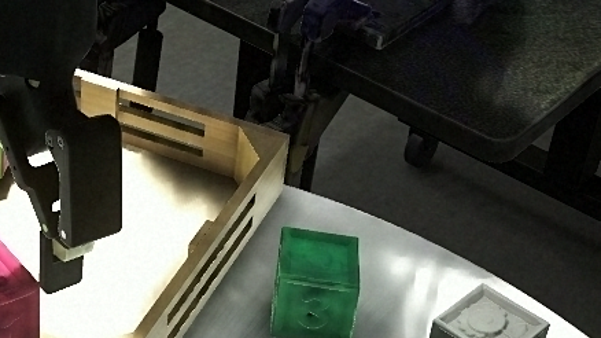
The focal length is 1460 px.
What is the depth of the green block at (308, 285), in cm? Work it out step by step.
True size: about 5.5 cm
Edge pixels: (274, 281), (359, 293)
Apparent size = sqrt((359 - 274)^2 + (293 - 281)^2) = 86 px
Distance from the camera = focal length * true size / apparent size = 1460 * 5.5 / 86 = 93.4 cm
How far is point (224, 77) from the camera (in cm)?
258.1
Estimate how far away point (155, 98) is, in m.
1.084
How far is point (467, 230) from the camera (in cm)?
228.3
